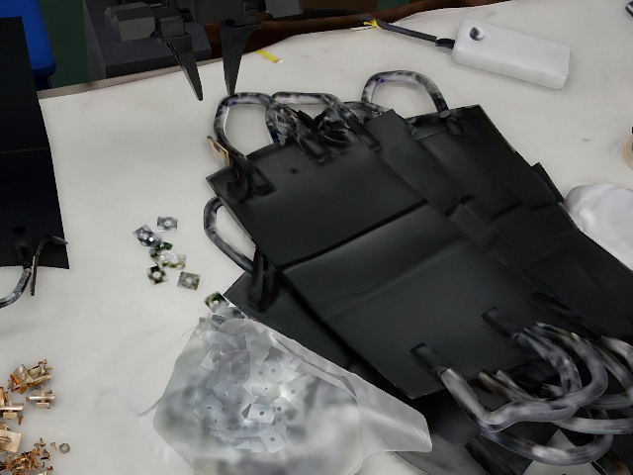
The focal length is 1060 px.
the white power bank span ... 0.15 metres
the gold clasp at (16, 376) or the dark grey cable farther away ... the dark grey cable
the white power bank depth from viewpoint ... 1.41 metres
